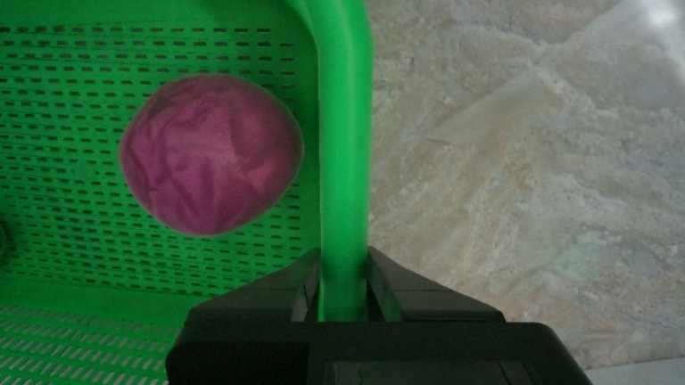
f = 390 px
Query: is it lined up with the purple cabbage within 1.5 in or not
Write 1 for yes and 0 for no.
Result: 0
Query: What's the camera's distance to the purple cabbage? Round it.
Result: around 6 in
